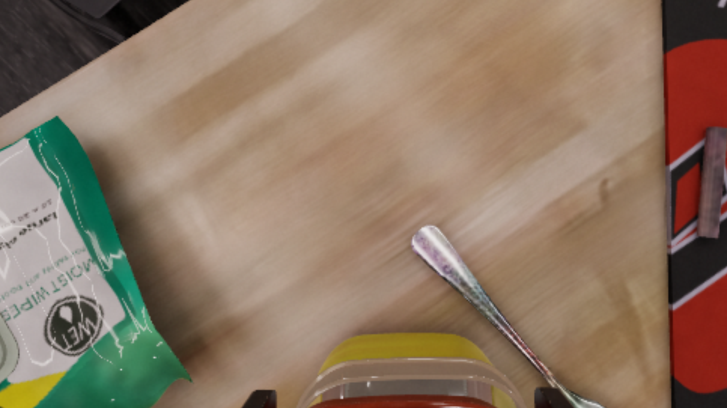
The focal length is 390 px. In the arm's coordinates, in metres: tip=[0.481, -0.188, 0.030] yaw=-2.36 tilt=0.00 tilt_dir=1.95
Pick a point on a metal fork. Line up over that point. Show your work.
Metal fork: pixel (452, 268)
Going straight down, the gripper lands at: (395, 302)
Offset right in the image ≈ 0.035 m
Offset up in the image ≈ 0.022 m
Image right, in the arm's axes = (cos(yaw), sin(yaw)) = (cos(-2.36), sin(-2.36)) = (-0.710, -0.704)
Image up, in the arm's axes = (-sin(yaw), cos(yaw)) = (0.704, -0.710)
Move = offset right × image right + offset up × image up = 0.035 × (-0.710, -0.704) + 0.022 × (0.704, -0.710) = (-0.009, -0.040) m
Target = tip + move = (0.481, -0.188) + (-0.009, -0.040) = (0.472, -0.228) m
Length of the move = √((-0.009)² + (-0.040)²) = 0.041 m
Lined up before moving (within 0.02 m)? 0.041 ≥ 0.02, so no
